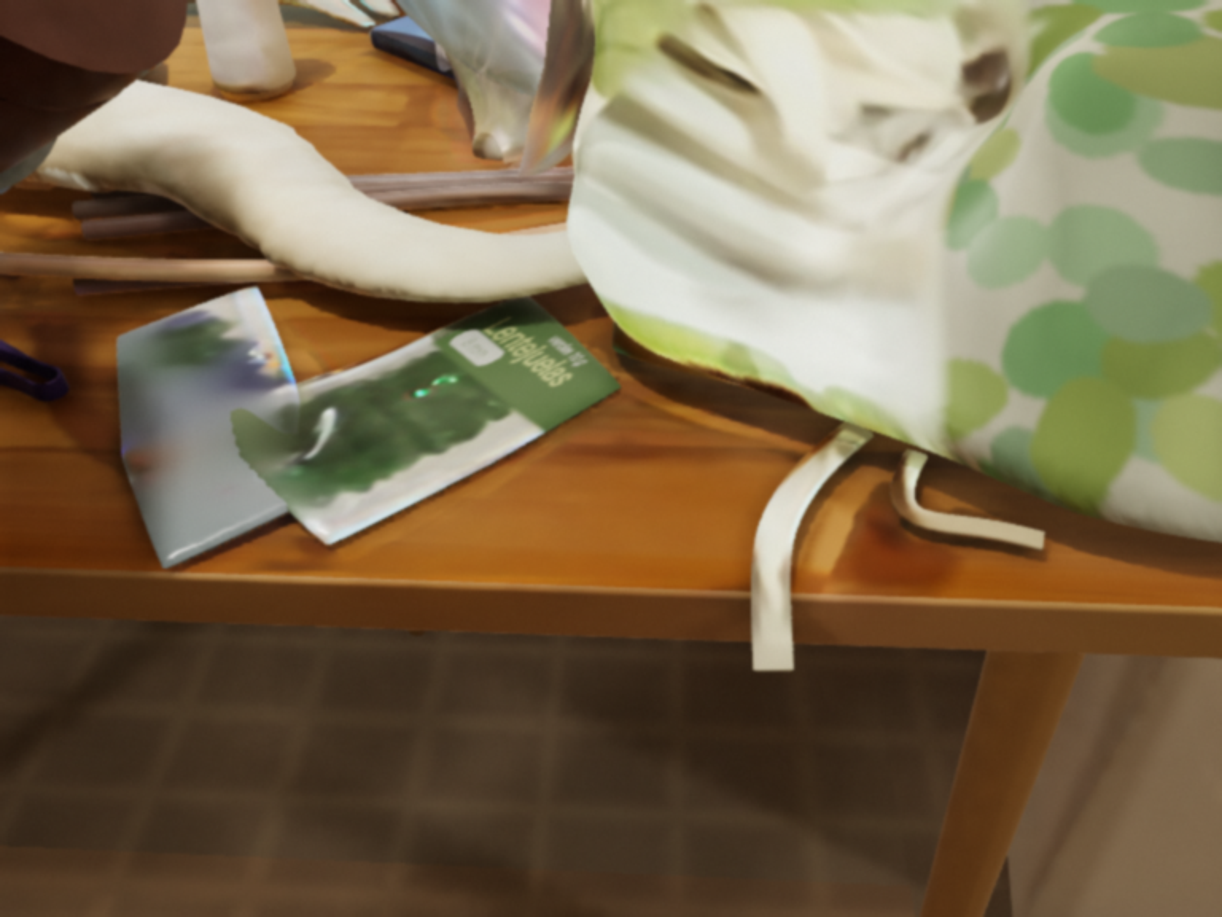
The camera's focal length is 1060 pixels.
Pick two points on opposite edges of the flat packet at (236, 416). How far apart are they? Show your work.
Actual span ≈ 6.5 cm
Edge pixels: (122, 459), (298, 394)
Span in the image = √((298 - 122)² + (459 - 394)²) = 188 px
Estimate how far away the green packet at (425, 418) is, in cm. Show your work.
Actual span ≈ 13.6 cm
Edge pixels: (265, 484), (588, 351)
Span in the image = √((588 - 265)² + (484 - 351)²) = 349 px
Distance from the camera = focal length · actual span / span in the image = 1060 · 13.6 / 349 = 41.3 cm
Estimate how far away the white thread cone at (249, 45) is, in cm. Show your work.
Actual span ≈ 4.6 cm
Edge pixels: (207, 54), (287, 38)
Span in the image = √((287 - 207)² + (54 - 38)²) = 82 px
Distance from the camera = focal length · actual span / span in the image = 1060 · 4.6 / 82 = 59.5 cm
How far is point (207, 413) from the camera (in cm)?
39.7
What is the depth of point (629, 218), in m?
0.388
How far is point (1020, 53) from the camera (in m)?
0.414
